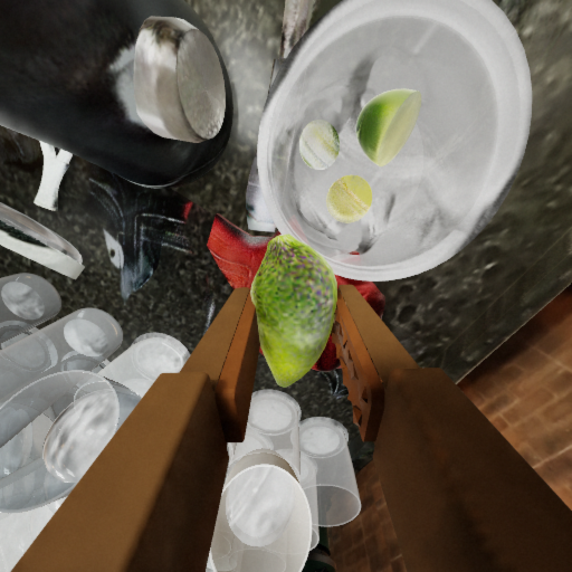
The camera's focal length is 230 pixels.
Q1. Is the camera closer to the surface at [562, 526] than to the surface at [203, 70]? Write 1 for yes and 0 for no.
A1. 1

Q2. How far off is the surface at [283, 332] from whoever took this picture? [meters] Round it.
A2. I'd estimate 0.05 meters.

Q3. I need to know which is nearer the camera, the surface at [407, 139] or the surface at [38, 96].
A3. It's the surface at [38, 96].

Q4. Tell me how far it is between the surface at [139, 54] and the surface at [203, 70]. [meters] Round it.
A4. Somewhere around 0.03 meters.

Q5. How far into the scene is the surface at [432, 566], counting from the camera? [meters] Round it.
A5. It's roughly 0.02 meters from the lens.

